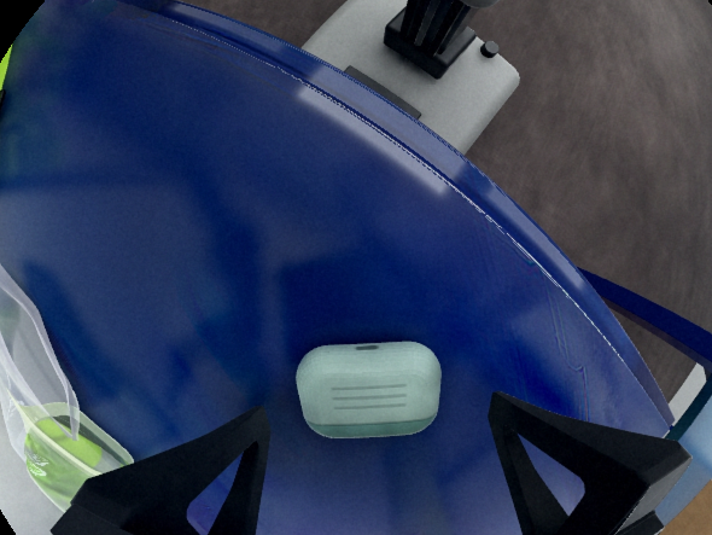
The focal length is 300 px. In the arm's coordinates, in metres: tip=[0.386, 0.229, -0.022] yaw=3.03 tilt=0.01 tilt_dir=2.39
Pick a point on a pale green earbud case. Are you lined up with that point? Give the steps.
Pale green earbud case: at (379, 401)
Where the gripper would land: (378, 406)
Error right in the image: about 0.001 m
Error up in the image: about 0.003 m
Image right, in the arm's axes = (cos(yaw), sin(yaw)) = (cos(3.03), sin(3.03)) = (-0.994, 0.111)
Image up, in the arm's axes = (-sin(yaw), cos(yaw)) = (-0.111, -0.994)
Move = error right * image right + error up * image up = 0.001 * (-0.994, 0.111) + 0.003 * (-0.111, -0.994) = (-0.001, -0.003) m
Target = tip + move = (0.386, 0.229) + (-0.001, -0.003) = (0.385, 0.226) m
Length of the move = sqrt((-0.001)^2 + (-0.003)^2) = 0.003 m
Lined up (within 0.02 m)? 0.003 < 0.02, so yes
